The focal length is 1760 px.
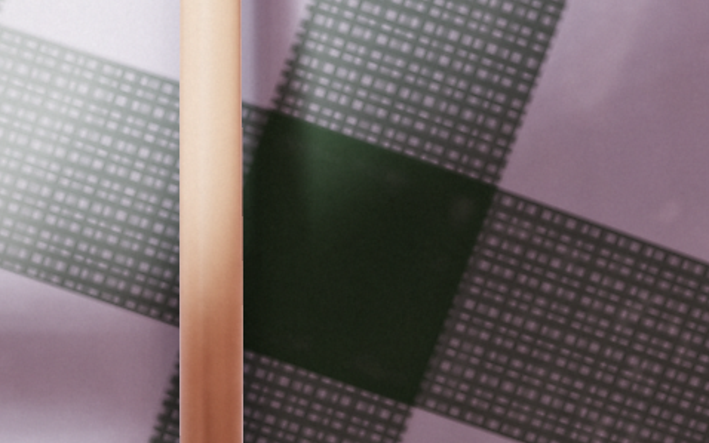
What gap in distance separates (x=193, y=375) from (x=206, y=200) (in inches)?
0.70

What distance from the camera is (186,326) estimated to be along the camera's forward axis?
17.4 centimetres

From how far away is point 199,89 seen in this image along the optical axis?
0.168m

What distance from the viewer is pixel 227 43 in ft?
0.551

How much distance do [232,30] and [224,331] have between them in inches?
1.17

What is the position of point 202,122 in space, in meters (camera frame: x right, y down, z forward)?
(-0.015, -0.010, 0.169)

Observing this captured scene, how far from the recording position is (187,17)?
167mm

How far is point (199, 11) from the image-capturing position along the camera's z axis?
167 mm

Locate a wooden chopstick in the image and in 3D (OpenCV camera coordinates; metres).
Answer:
(203, 180), at (-0.015, -0.004, 0.170)

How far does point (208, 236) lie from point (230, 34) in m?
0.020

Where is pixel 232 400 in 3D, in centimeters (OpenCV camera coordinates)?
(-1.2, 1.8, 17.6)

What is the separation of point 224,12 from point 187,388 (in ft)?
0.124

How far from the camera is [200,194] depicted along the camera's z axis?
17.0 centimetres

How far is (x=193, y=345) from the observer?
0.174 m

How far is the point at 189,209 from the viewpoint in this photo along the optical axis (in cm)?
17.1
